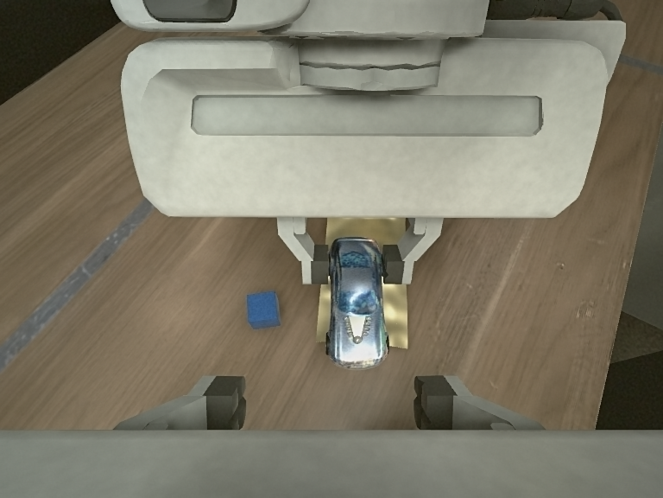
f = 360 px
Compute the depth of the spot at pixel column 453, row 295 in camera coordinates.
Approximately 34.3 cm.
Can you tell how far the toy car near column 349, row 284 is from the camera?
Its depth is about 19.5 cm.
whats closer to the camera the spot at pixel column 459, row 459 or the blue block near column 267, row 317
The spot at pixel column 459, row 459.
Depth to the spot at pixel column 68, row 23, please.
Estimated at 49.7 cm.
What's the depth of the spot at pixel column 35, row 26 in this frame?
I'd estimate 46.8 cm.
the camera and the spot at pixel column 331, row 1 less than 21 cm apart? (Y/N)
Y
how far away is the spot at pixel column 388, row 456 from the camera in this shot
7.0 cm or so.
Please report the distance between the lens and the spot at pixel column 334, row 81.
The spot at pixel column 334, row 81 sits about 12.8 cm away.
